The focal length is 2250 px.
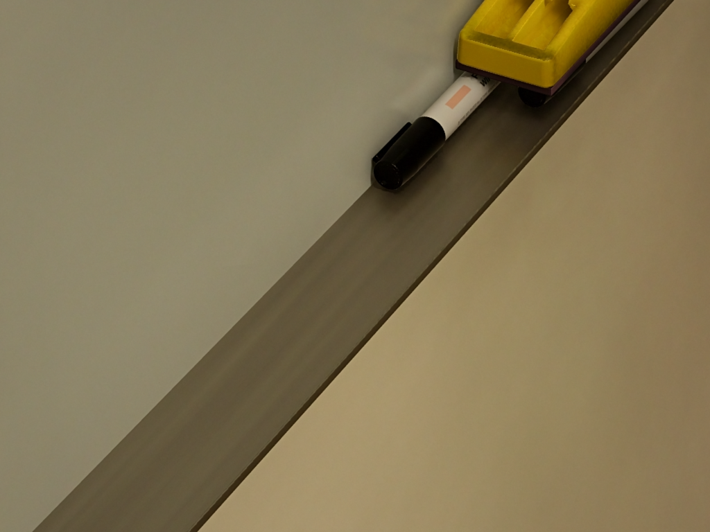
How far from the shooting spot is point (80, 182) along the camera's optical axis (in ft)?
2.712

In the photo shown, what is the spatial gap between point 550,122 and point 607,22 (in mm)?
63

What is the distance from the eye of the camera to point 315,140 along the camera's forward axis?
0.984 metres

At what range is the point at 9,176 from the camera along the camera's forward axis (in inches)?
30.93

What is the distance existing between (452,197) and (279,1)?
0.157 m

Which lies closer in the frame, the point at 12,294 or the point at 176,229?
the point at 12,294

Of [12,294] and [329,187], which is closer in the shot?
[12,294]

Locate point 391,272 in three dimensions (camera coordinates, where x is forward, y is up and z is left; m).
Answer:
(0.991, -0.003, -0.016)

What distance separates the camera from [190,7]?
86.1 centimetres

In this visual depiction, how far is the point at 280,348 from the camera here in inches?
37.42

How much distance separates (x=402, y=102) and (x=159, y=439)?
0.230 m

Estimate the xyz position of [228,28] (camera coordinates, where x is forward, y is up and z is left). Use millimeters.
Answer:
(891, 94, 50)

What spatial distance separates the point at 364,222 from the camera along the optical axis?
1.023 meters

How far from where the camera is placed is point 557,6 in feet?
3.631

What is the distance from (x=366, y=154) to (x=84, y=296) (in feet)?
0.723

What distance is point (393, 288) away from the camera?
3.219 feet

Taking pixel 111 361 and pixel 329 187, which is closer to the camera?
pixel 111 361

